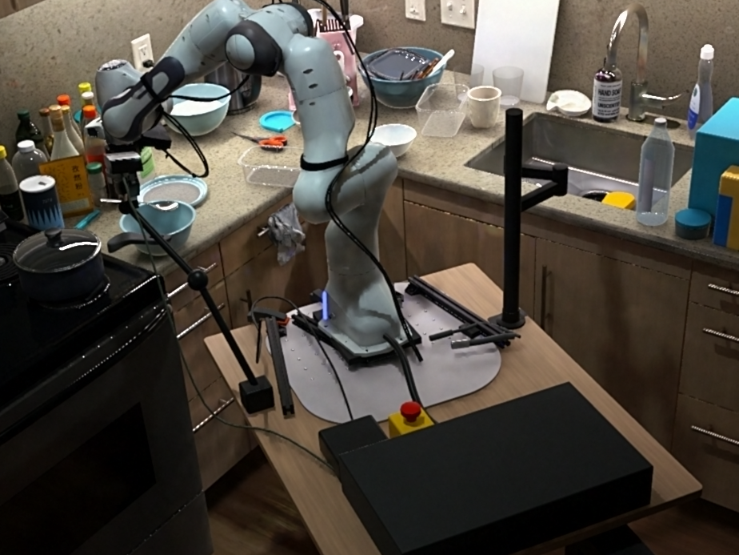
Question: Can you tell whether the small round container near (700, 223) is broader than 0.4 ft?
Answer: no

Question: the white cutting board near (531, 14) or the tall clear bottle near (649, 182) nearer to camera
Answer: the tall clear bottle

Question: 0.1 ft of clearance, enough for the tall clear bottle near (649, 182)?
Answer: no

